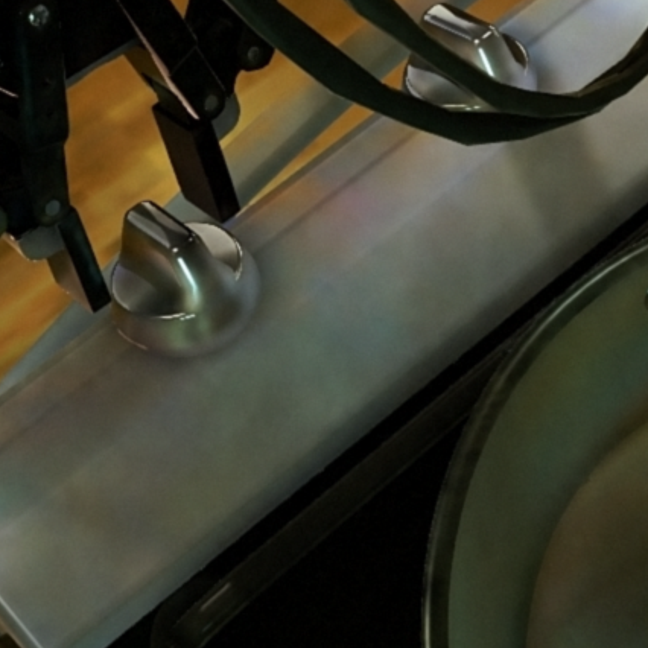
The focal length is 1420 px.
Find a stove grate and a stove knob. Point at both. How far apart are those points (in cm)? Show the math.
Stove grate: pixel (192, 633), depth ~ 40.7 cm
Stove knob: pixel (201, 306), depth ~ 43.7 cm
Gap across the image ~ 9.4 cm
Depth gap = 43.7 - 40.7 = 3.0 cm
Distance = sqrt(gap across the image**2 + depth gap**2) = sqrt(9.4**2 + 3.0**2) = 9.9 cm
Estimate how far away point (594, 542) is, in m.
0.41
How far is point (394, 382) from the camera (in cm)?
44.5
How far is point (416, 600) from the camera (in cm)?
45.3
